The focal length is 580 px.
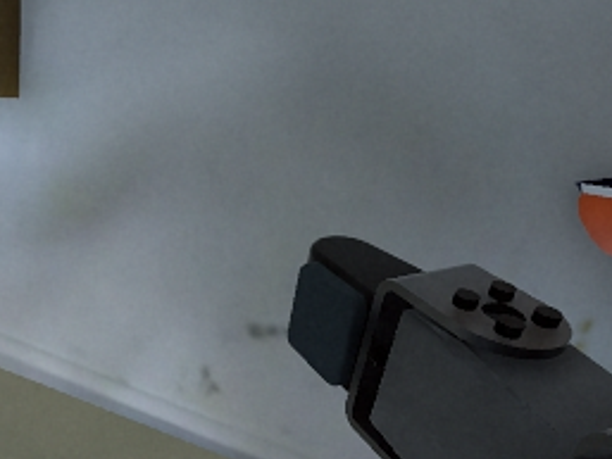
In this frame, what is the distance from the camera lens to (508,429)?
92mm

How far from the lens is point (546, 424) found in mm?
88

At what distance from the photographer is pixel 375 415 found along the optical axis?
4.64 inches

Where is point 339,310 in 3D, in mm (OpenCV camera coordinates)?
(4, 16, 117)

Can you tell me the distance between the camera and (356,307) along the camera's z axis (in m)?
0.114

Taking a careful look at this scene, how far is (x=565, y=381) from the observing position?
0.097 meters

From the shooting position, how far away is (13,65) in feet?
0.832

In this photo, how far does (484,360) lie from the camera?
0.097 m

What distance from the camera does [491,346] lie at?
97 millimetres

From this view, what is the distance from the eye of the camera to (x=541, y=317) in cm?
10.3
